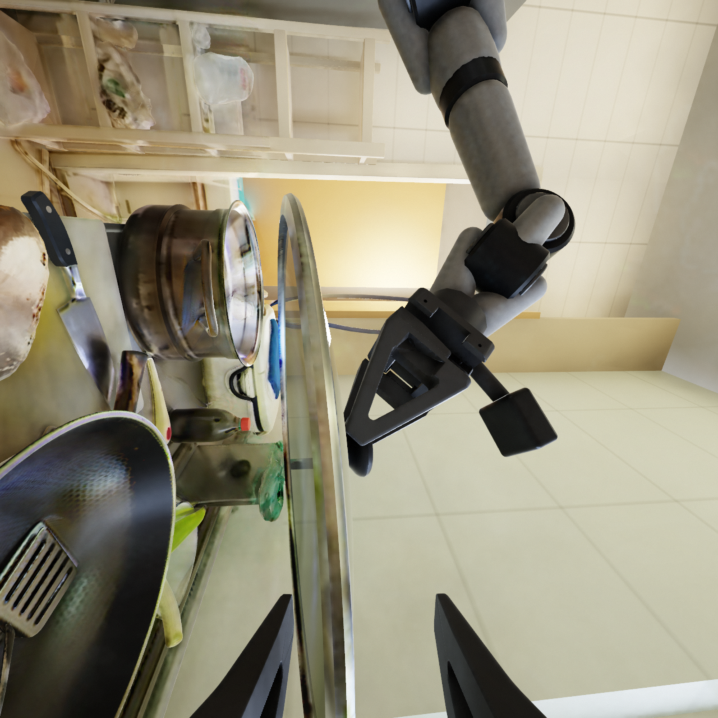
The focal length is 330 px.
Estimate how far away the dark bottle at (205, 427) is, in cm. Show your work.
True size ≈ 6.3 cm
Opposite edges: (205, 408), (205, 441)
Size in the image = 441 − 408 = 33 px
Depth = focal length × true size / size in the image = 330 × 6.3 / 33 = 63.0 cm
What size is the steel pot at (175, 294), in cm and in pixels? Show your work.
True size ≈ 25.8 cm
Opposite edges: (187, 206), (195, 361)
Size in the image = √((195 − 187)² + (361 − 206)²) = 155 px
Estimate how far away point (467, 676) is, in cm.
7.2
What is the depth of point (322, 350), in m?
0.078
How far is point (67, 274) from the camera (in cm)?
35.8
